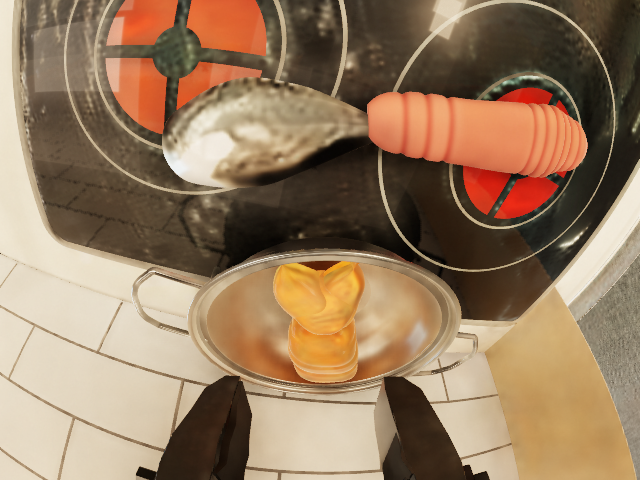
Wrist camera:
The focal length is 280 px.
Depth reading at the orange toy at x=316, y=354 in inches? Roughly is fine. 4
Any idea how far the orange toy at x=316, y=354 is from pixel x=109, y=134 in inches? Roughly is fine. 4
Say whether pixel x=567, y=282 sits closer to the lens than pixel x=51, y=217 does. no
Which is closer to where the photo was taken from, pixel x=48, y=175 or the spoon at x=544, y=140? spoon at x=544, y=140
From the camera's point of view, which is nearer: pixel x=181, y=340 or pixel x=333, y=20? pixel x=333, y=20
Where along the depth axis is pixel x=188, y=197, counting from the camera in inches? Roughly is fine. 3
What depth would a depth sensor at the camera report for pixel x=109, y=134 in inches? Roughly is fine. 3
